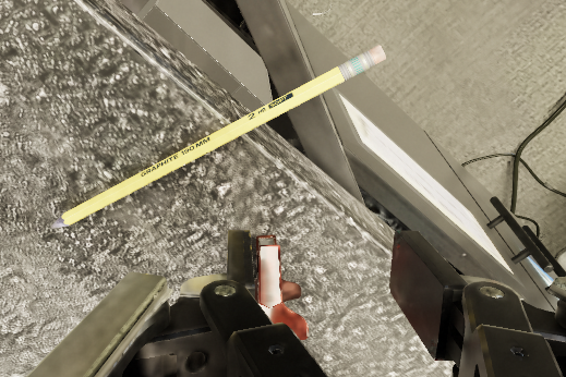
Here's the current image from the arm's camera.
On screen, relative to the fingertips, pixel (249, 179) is higher.
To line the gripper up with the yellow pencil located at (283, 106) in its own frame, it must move 1.5 in up.
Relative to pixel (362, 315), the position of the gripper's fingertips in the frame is higher.
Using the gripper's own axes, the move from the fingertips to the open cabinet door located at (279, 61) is 0.1 in to the left, 2.1 in up and 4.8 in forward.
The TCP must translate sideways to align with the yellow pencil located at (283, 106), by 0.2 in to the left.
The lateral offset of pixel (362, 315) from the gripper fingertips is 2.0 in to the right.
